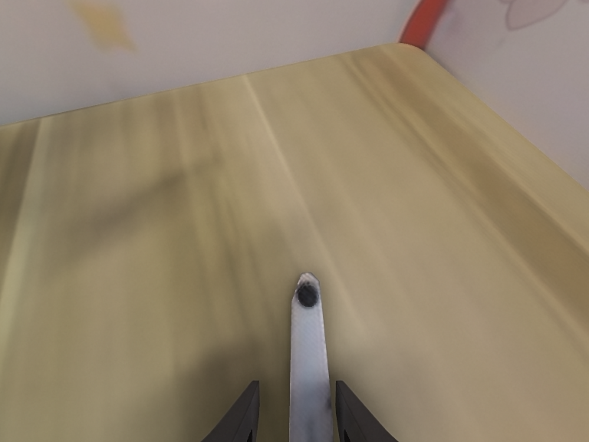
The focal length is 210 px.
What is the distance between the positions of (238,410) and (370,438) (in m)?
0.04

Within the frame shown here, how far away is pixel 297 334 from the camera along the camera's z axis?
92 mm

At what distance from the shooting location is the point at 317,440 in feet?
0.25

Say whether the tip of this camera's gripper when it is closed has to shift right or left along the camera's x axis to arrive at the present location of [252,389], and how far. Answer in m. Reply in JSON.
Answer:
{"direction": "left", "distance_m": 0.017}

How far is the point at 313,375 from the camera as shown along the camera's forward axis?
86 mm

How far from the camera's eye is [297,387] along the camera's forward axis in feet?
0.28

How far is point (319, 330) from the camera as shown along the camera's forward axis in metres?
0.09

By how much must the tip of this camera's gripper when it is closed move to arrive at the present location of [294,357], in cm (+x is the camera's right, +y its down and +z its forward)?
(-0.1, -1.5, 0.1)

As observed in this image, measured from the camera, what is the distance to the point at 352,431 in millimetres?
64

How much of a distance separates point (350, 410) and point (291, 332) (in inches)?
1.37

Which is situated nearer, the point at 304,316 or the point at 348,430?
the point at 348,430

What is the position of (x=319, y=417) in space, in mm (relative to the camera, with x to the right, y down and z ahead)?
(10, 76, 80)

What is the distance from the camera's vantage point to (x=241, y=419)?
6.1cm

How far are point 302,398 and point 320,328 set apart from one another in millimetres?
27

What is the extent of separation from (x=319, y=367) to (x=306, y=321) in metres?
0.02

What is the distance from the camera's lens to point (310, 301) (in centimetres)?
9.7

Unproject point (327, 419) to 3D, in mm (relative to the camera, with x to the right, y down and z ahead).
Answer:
(13, 77, 80)

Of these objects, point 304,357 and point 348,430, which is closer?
point 348,430

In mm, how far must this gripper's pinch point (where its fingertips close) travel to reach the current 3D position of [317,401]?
10

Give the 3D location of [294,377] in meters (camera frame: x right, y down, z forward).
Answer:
(0.000, 0.065, 0.086)

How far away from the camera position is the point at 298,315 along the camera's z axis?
0.10 meters

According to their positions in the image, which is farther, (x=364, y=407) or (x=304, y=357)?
(x=304, y=357)
